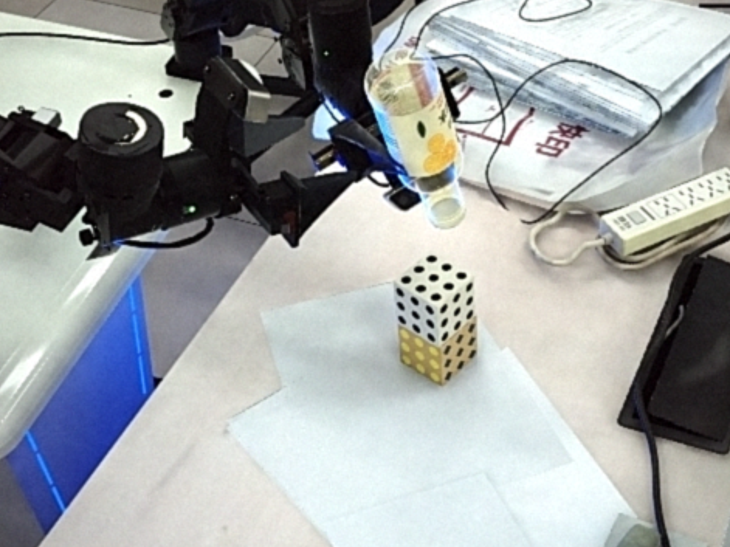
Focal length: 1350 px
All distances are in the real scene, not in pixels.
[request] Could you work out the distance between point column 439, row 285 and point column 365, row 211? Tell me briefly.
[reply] 0.29 metres
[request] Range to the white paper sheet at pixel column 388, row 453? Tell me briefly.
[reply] The depth is 1.32 metres.
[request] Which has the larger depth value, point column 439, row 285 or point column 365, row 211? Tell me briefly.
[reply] Point column 365, row 211 sits farther back.
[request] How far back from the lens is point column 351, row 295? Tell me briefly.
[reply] It's about 1.48 metres away.
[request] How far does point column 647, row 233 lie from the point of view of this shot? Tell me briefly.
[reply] Somewhere near 1.46 metres.
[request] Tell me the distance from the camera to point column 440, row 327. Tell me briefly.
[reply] About 1.32 metres.
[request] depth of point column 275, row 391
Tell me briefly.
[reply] Approximately 1.39 metres.
